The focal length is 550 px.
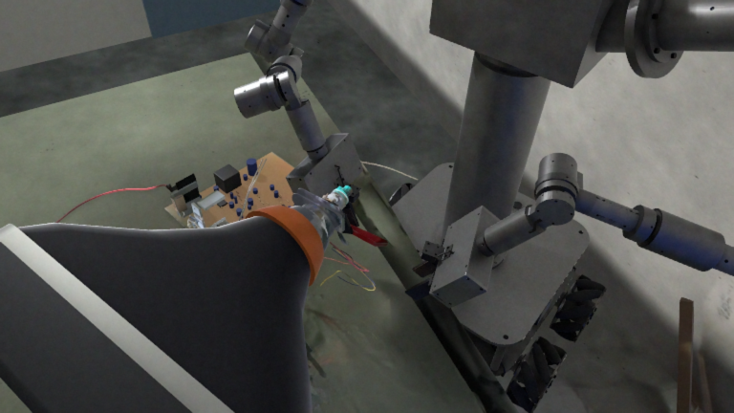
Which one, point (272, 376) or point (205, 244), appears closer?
point (272, 376)

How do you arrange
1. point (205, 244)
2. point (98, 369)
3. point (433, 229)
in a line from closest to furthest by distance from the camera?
point (98, 369), point (205, 244), point (433, 229)

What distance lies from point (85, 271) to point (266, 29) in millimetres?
793

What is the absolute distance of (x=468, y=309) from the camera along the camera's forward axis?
1.306m

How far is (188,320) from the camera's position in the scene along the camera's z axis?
0.547 meters

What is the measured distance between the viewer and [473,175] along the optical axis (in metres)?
1.194

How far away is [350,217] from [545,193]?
0.427m

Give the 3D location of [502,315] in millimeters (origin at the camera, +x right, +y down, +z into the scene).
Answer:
(320, 257, 1297)

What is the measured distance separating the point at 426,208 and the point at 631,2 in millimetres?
829

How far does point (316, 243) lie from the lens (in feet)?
2.334

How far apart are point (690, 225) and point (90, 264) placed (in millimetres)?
761

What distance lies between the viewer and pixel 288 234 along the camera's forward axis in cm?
68.9

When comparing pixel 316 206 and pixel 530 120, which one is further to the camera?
pixel 530 120

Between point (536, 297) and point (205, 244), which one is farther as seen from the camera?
point (536, 297)

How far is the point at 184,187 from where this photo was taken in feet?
3.857

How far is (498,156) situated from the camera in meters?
1.136

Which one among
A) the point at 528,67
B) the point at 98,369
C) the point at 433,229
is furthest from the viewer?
the point at 433,229

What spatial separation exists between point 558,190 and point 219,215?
0.754 meters

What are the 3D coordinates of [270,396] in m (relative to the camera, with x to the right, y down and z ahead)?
(-0.087, 0.172, 0.498)

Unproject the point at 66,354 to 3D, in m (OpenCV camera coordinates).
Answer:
(-0.268, 0.132, 0.489)

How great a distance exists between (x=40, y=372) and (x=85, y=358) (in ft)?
0.120

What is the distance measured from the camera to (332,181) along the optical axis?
992mm

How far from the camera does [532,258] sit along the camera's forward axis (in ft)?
4.667
